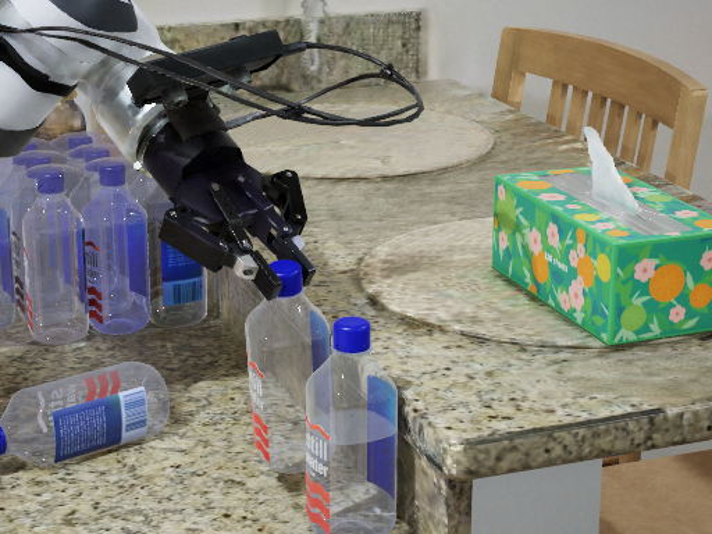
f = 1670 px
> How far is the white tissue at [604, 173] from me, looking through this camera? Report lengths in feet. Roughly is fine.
5
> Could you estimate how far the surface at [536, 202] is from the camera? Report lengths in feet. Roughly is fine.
5
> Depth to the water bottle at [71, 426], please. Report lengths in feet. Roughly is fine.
5
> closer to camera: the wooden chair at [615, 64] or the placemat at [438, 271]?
placemat
